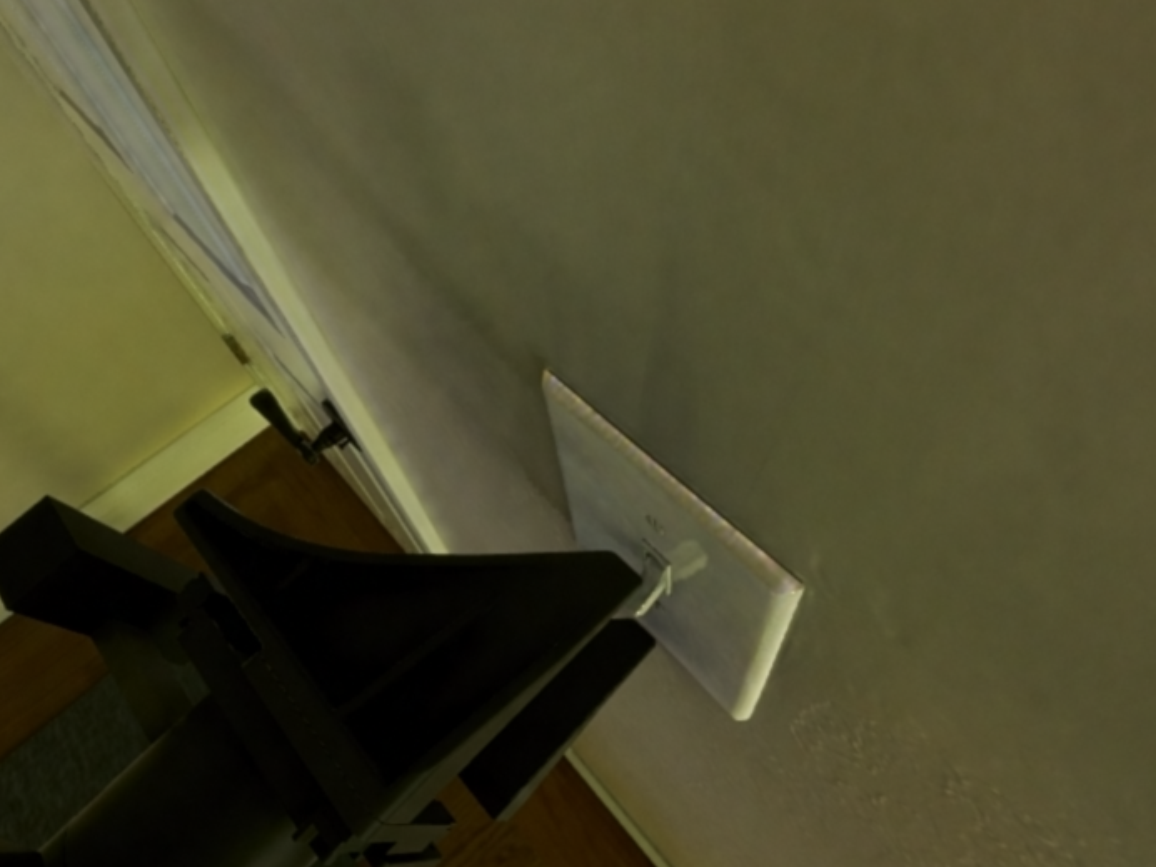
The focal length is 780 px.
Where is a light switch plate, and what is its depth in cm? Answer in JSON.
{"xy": [753, 602], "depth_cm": 17.7}
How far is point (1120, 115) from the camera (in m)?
0.060
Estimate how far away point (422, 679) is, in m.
0.192
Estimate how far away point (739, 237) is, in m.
0.106
